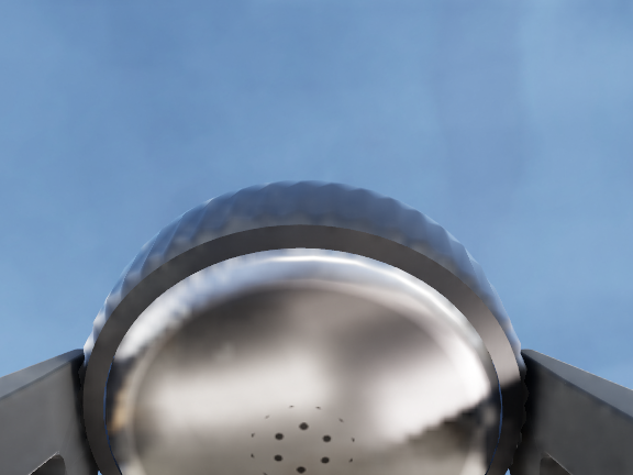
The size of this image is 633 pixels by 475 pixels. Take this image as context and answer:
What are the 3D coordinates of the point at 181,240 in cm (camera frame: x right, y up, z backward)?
(-1.5, 0.0, -7.0)

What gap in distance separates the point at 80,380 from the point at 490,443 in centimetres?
5.1

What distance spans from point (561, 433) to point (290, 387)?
0.099 ft

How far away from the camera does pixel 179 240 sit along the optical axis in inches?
2.75

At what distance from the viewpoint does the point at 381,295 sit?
69mm

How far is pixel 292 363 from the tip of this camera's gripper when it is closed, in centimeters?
1.9

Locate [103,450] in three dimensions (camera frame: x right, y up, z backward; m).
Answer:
(-0.027, -0.027, -0.079)

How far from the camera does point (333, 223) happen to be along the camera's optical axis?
0.068 m

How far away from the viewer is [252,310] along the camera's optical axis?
0.069 meters

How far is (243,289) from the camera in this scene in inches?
2.70

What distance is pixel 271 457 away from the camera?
0.075 metres

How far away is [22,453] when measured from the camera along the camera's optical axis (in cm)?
6.4

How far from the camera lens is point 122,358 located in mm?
73

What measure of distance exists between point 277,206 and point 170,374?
0.075 ft

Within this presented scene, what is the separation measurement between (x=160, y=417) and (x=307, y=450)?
0.058ft

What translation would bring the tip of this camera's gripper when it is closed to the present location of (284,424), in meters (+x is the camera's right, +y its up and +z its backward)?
(-0.002, -0.001, 0.015)

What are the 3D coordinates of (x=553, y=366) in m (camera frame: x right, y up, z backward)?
(0.028, -0.015, -0.074)

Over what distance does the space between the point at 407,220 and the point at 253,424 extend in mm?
30

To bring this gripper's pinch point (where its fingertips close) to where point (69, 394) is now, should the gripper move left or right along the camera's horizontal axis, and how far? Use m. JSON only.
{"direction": "left", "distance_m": 0.028}

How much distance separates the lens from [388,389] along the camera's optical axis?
0.236 feet
